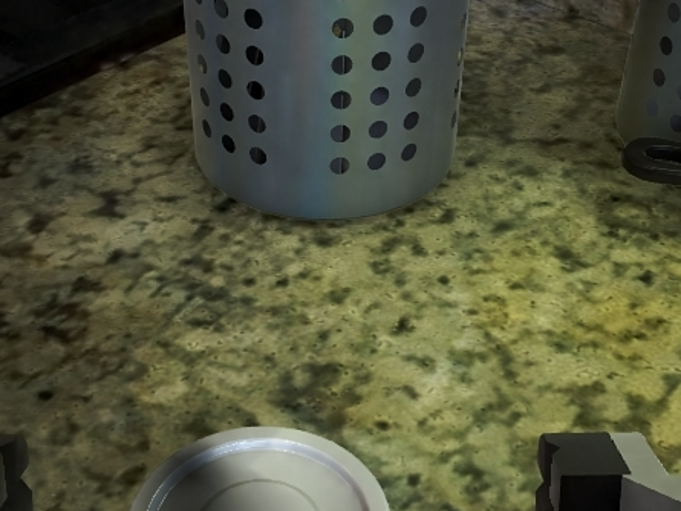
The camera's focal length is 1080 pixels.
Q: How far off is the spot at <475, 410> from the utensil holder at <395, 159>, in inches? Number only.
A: 4.7
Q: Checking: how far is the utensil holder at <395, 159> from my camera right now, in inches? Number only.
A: 17.4
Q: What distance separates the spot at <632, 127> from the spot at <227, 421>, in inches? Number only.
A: 9.5
